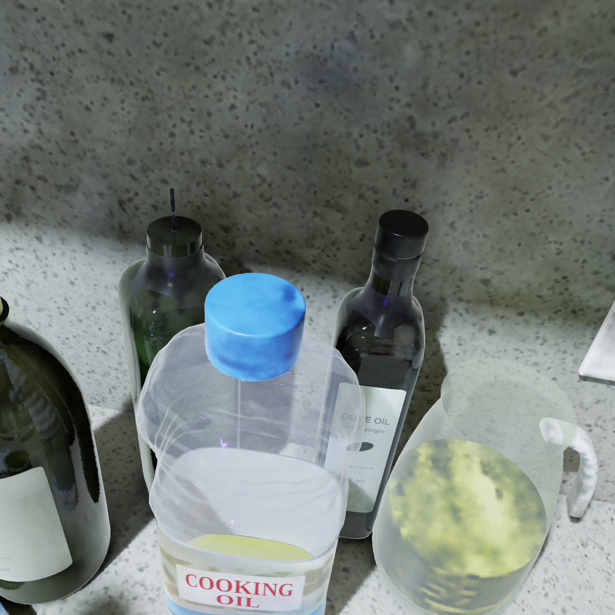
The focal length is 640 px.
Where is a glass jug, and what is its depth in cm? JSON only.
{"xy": [508, 474], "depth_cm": 35.9}
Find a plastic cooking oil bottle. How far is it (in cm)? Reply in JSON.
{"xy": [244, 490], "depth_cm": 30.0}
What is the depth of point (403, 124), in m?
0.36
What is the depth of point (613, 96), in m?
0.33
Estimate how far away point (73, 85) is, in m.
0.38
